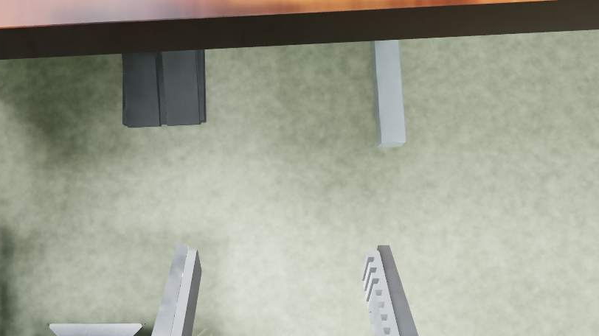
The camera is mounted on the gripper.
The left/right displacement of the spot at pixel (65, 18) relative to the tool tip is one hundred forty-two millimetres to the left.
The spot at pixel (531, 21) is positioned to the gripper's right.
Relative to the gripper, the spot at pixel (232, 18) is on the left.
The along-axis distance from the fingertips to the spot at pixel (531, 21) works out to two hundred twenty-four millimetres.
